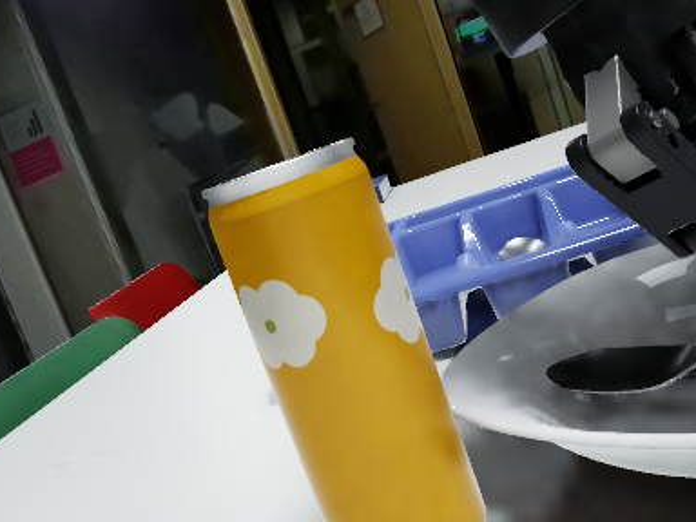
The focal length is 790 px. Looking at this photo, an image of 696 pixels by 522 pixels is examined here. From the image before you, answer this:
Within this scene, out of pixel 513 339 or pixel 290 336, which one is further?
pixel 513 339

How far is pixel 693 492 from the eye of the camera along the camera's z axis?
0.869 ft

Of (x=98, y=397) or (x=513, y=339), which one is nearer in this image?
(x=513, y=339)

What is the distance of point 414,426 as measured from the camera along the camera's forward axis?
10.24 inches

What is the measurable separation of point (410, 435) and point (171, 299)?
52.36 inches

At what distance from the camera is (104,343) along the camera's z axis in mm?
969

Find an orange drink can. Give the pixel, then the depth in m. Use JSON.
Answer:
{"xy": [343, 265], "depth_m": 0.249}

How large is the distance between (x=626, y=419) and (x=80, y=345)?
2.475 feet

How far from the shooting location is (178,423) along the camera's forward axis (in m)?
0.547

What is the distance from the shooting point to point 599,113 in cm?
23.0

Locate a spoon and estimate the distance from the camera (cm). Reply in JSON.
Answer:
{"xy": [638, 372], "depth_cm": 32.1}

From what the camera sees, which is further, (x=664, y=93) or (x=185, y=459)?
(x=185, y=459)

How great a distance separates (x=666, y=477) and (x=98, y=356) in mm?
793

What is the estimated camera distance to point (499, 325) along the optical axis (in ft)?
1.242

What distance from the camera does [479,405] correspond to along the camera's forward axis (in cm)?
29.9

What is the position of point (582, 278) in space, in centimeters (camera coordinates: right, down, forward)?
(12.1, 0.9, 40.9)

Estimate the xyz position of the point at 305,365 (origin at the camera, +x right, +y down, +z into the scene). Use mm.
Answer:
(-14, 34, 254)

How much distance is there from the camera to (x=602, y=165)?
0.748ft

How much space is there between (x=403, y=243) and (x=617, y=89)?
0.483 m
